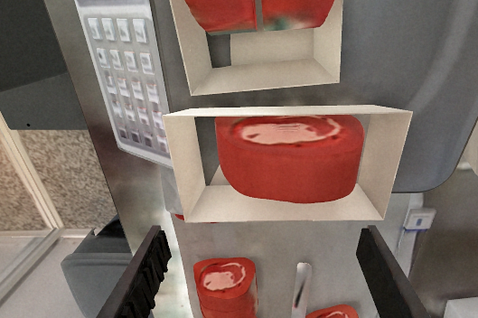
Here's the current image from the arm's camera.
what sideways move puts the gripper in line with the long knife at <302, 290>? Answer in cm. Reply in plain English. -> Roughly 6.4 cm right.
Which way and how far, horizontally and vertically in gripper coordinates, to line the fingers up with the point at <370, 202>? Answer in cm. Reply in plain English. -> Move the gripper 8.2 cm right and 2.5 cm down.
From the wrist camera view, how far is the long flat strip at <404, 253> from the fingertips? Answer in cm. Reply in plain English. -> I'd put it at 36.7 cm.
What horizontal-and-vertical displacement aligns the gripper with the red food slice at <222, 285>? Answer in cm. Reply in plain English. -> That's 6.0 cm left and 23.8 cm down.
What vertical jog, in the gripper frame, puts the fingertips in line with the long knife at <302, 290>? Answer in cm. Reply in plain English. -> I'd say 30.9 cm down.
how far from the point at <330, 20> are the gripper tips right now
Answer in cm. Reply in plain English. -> Around 12.0 cm, I'd say.
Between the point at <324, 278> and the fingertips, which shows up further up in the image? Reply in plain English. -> The fingertips are further up in the image.
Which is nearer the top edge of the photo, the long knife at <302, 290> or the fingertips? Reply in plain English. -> The fingertips are closer to the top edge than the long knife at <302, 290>.
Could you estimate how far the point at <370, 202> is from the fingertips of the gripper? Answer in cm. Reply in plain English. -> The point at <370, 202> is 10.6 cm away.
